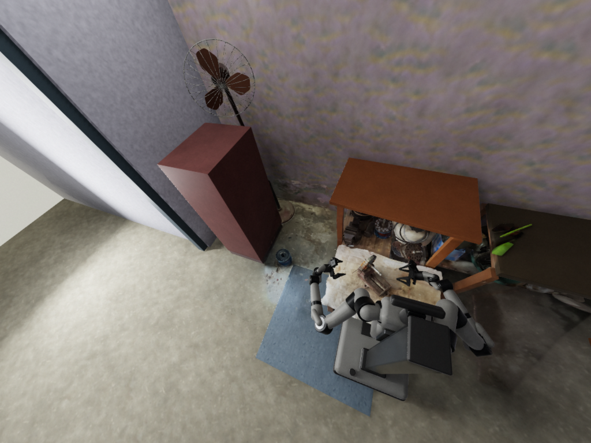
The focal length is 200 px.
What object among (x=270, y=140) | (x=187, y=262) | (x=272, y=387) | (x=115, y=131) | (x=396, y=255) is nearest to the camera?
(x=115, y=131)

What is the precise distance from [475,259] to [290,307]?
61.40 inches

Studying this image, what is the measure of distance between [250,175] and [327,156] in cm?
75.0

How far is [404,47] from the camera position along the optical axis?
111.6cm

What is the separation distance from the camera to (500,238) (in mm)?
1353

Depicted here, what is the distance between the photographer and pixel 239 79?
1.352 meters

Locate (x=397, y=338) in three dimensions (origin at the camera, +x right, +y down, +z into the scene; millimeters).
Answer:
(372, 427, 747)

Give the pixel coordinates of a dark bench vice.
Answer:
[355, 228]

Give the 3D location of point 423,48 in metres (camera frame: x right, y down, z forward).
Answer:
(0.679, -0.921, 1.086)

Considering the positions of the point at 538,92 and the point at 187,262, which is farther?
the point at 187,262

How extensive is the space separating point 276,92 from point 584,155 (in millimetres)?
1946

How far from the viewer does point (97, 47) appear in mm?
1167

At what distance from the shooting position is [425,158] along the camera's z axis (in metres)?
1.528

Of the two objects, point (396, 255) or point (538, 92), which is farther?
point (396, 255)

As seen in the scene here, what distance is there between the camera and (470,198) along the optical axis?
1363 mm

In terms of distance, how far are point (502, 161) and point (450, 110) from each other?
506 millimetres

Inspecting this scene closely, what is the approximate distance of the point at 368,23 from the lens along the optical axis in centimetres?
110.2

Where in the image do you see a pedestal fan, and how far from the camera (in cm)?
[205, 61], 123.7 cm

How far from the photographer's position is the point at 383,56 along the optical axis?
1182 millimetres
